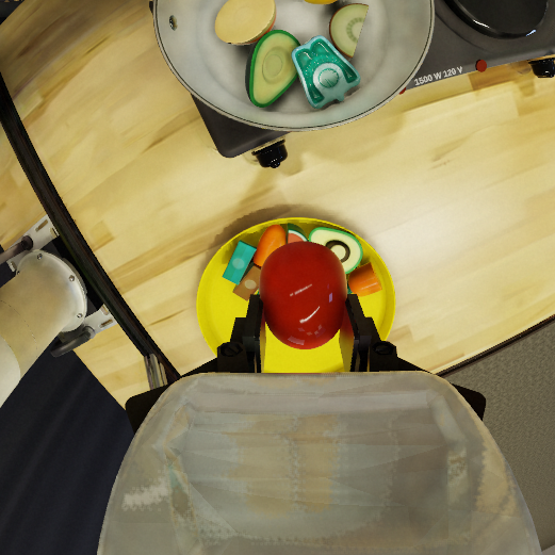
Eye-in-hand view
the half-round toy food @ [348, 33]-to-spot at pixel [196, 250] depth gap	19.4 centimetres.
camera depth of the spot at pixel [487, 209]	38.1 centimetres.
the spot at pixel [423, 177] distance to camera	37.0 centimetres.
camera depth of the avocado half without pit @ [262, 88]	24.2 centimetres.
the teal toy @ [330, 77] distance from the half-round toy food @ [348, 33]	4.0 centimetres.
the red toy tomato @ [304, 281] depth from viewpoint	15.6 centimetres.
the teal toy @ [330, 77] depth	24.3 centimetres.
